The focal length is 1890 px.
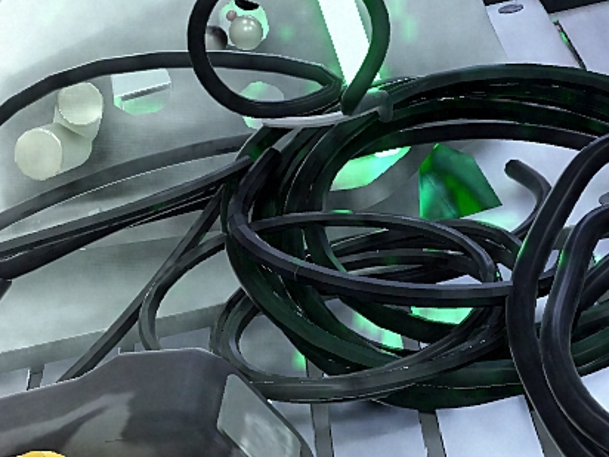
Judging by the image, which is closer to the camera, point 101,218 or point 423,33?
point 101,218

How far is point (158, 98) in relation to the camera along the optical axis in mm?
790

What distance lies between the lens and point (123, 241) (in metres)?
0.651

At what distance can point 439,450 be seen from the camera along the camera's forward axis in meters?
0.521

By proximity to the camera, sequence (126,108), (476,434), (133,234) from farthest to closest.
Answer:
(126,108)
(133,234)
(476,434)

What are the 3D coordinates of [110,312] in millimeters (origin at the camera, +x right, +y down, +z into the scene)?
(-64, 28, 622)

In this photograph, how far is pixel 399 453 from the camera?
0.515 m

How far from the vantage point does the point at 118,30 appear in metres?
0.644

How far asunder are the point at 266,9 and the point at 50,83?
7.8 cm

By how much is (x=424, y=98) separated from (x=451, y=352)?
0.123 meters

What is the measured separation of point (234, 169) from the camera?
596mm

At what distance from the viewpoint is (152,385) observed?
1.567 ft

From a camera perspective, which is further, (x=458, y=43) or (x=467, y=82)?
(x=458, y=43)

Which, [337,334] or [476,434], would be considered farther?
[337,334]

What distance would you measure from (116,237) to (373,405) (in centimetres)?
14.6

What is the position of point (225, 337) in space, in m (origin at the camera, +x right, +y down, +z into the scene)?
(-0.023, 0.032, 0.561)

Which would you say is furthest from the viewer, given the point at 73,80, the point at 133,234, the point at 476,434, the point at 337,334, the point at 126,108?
the point at 126,108

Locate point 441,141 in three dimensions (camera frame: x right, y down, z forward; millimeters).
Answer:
(46, -29, 634)

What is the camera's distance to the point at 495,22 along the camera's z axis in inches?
32.01

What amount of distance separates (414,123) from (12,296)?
0.151m

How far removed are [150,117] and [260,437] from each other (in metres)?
0.203

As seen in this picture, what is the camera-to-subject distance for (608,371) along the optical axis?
0.530 metres

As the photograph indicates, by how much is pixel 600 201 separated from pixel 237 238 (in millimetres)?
127
